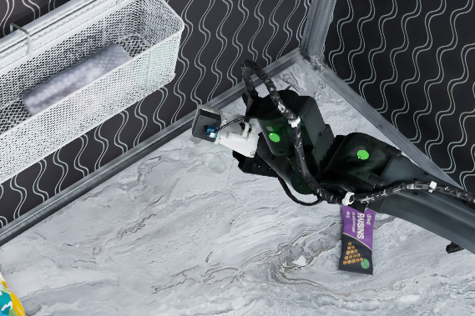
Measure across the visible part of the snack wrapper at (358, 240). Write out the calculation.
True size: about 4.7 cm
Endpoints: (342, 239), (372, 241)
Apparent size = sqrt((372 - 342)^2 + (241 - 239)^2) = 30 px
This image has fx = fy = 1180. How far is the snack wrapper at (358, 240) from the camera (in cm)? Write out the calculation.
Depth = focal length * true size / apparent size = 1180 * 4.7 / 30 = 184.9 cm
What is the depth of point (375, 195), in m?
1.376
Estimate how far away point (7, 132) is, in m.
1.433
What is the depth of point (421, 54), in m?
1.895
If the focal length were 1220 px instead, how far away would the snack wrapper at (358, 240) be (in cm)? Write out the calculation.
Depth = focal length * true size / apparent size = 1220 * 4.7 / 30 = 191.1 cm
